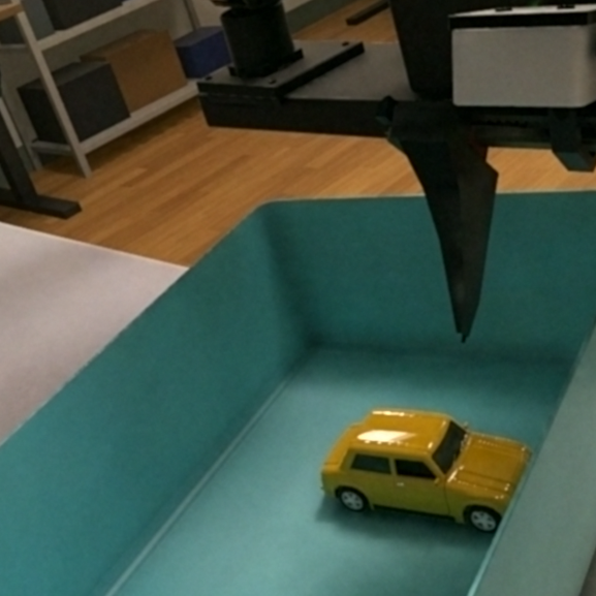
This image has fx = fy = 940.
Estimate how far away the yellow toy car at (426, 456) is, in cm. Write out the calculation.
Real span: about 4.9 cm
Opposite edges: (417, 515), (434, 413)
Span in pixels = sqrt((434 - 417)^2 + (515 - 413)^2) = 103 px
Depth = focal length * real span / span in pixels = 940 * 4.9 / 103 = 44.7 cm
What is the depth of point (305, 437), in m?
0.544
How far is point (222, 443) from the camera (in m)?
0.553
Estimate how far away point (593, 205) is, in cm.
49.1
